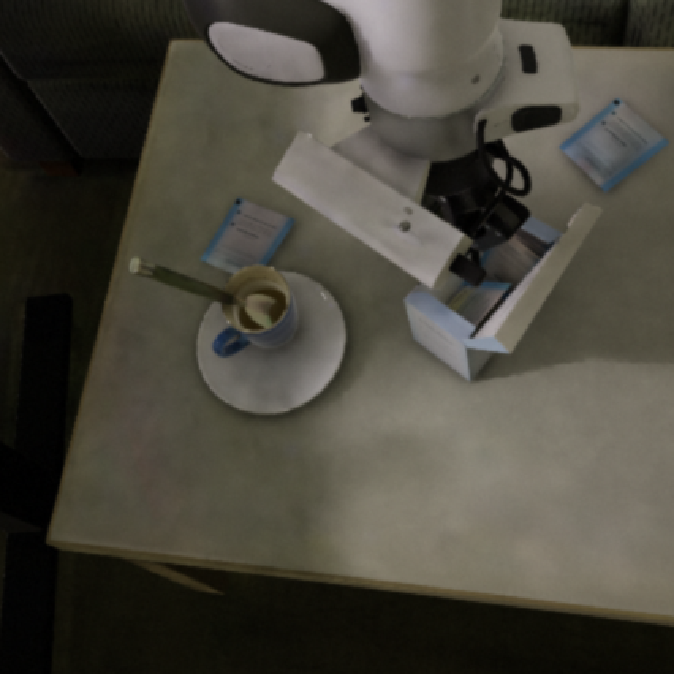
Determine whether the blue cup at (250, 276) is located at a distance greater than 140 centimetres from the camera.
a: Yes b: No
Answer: b: No
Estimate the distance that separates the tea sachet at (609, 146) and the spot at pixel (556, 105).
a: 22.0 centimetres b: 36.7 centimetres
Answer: b: 36.7 centimetres
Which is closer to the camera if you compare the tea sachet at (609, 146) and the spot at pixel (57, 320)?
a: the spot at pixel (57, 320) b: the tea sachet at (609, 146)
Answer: b: the tea sachet at (609, 146)
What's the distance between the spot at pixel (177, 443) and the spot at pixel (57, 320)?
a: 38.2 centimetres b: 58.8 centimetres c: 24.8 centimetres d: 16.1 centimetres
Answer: b: 58.8 centimetres
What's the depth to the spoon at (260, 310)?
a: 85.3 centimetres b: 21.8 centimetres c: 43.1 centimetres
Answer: a: 85.3 centimetres
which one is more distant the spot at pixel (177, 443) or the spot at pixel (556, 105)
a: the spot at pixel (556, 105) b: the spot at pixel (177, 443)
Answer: b: the spot at pixel (177, 443)
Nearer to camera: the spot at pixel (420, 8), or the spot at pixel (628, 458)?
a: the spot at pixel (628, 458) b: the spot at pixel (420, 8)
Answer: b: the spot at pixel (420, 8)
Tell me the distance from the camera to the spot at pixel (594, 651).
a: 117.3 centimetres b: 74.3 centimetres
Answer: a: 117.3 centimetres
